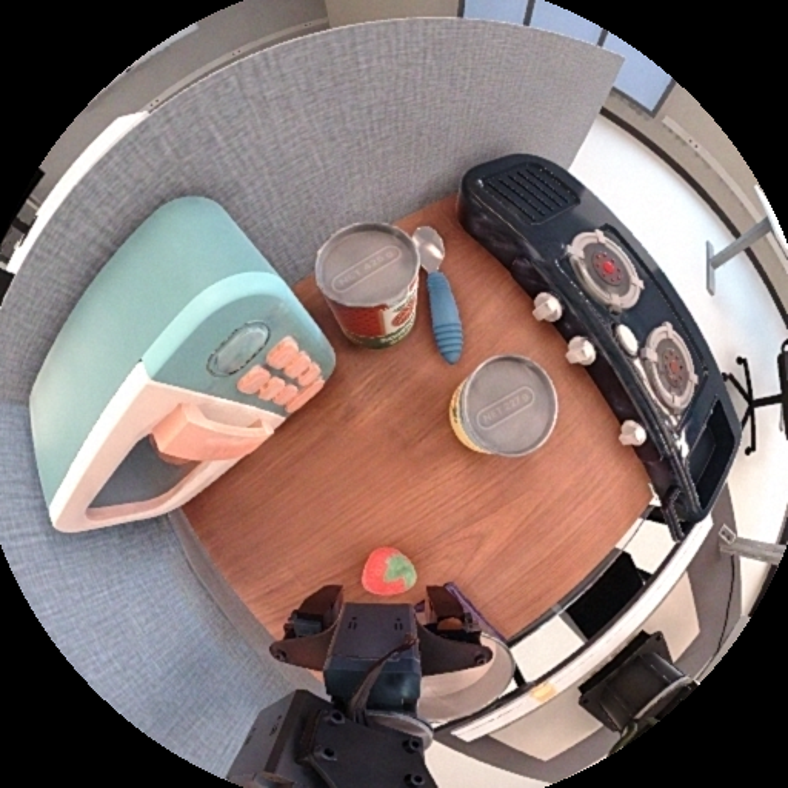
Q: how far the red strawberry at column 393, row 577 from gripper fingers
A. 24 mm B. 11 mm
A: A.
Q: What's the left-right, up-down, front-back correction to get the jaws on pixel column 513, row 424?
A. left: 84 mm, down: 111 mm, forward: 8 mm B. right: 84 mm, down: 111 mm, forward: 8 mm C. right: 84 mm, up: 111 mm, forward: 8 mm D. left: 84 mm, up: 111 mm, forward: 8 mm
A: C.
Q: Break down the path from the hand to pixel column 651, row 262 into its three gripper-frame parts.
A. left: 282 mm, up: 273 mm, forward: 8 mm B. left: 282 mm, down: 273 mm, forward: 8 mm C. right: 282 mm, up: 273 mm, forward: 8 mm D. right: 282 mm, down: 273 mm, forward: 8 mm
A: C.
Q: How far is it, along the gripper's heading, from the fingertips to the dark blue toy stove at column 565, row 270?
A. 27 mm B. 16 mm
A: B.
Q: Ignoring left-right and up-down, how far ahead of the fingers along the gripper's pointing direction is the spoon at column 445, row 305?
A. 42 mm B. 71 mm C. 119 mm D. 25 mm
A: A.
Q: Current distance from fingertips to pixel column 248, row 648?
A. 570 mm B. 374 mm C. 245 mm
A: C.
